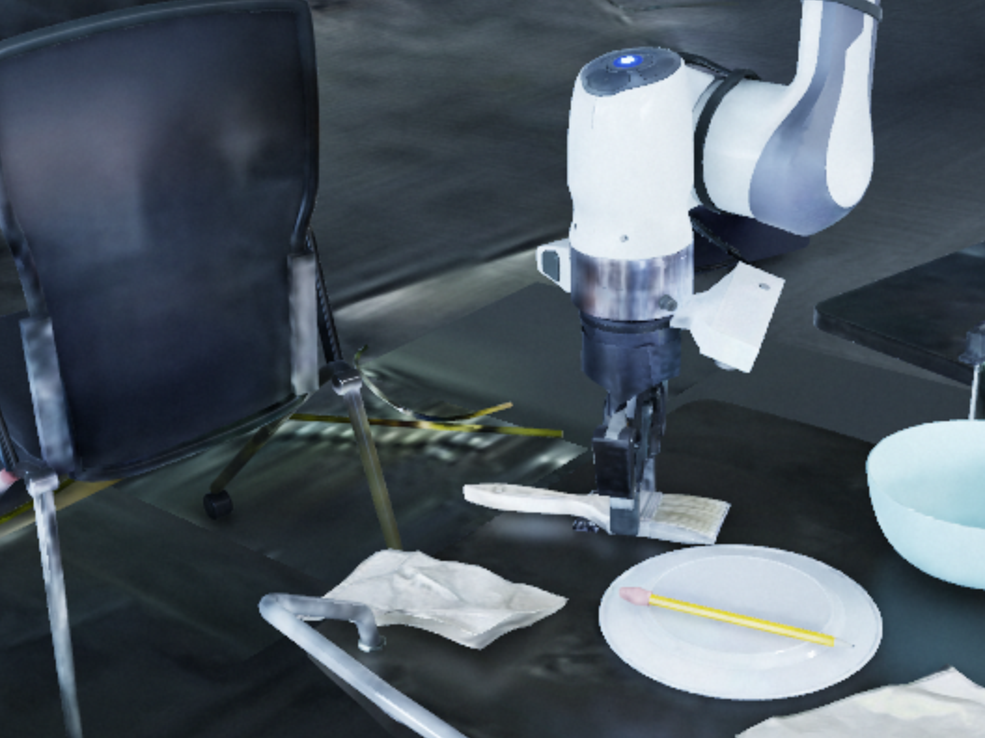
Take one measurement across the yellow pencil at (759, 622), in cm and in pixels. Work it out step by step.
True span ≈ 15.5 cm
Opposite edges: (619, 592), (846, 641)
Apparent span = √((846 − 619)² + (641 − 592)²) = 232 px
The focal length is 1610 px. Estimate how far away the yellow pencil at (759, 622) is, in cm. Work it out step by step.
Distance from the camera = focal length × true span / apparent span = 1610 × 15.5 / 232 = 107.6 cm
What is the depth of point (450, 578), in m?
1.166
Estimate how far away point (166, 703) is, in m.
2.247
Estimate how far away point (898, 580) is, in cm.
114.1
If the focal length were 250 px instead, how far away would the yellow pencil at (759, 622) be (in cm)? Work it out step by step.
Distance from the camera = focal length × true span / apparent span = 250 × 15.5 / 232 = 16.7 cm
